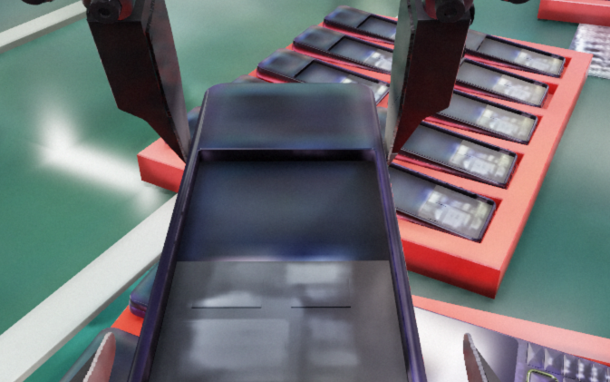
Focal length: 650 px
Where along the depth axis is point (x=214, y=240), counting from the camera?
148mm from the camera.

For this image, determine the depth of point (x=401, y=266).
It's 135mm away.

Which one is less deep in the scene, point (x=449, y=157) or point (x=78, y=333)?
Pretty sure it's point (x=78, y=333).

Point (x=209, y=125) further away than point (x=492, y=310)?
no

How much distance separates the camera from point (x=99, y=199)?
523mm from the camera.

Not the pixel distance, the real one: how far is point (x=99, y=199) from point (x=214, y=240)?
roughly 402mm

